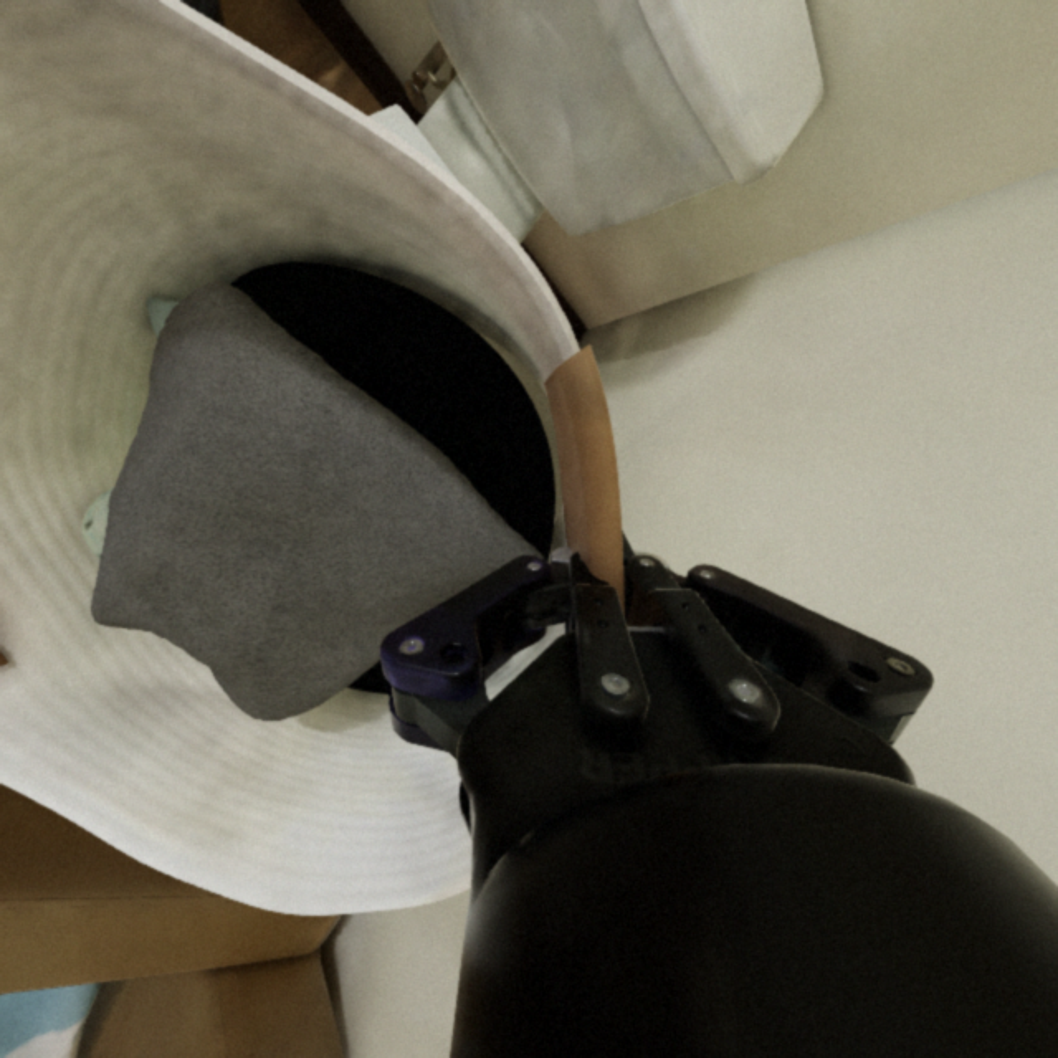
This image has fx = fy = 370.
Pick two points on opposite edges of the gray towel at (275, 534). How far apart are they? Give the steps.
Real size ≈ 17.7 cm
Edges: (183, 650), (381, 403)
Size in the image = √((381 - 183)² + (650 - 403)²) = 317 px
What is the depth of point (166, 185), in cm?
17.4
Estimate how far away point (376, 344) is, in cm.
26.8
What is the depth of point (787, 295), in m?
0.64
